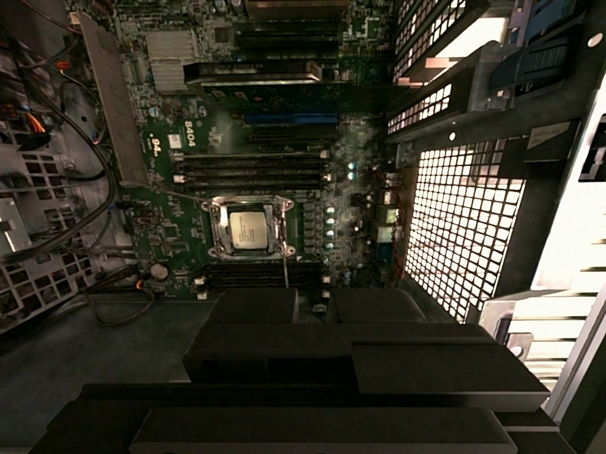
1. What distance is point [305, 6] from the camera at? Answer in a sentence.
The estimated depth of point [305, 6] from the camera is 6.1 in.
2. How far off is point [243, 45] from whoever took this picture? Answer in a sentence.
The scene depth at point [243, 45] is 6.7 in.
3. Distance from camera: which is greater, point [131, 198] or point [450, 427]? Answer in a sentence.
Checking point [131, 198] against point [450, 427], the farther from the camera turns out to be point [131, 198].
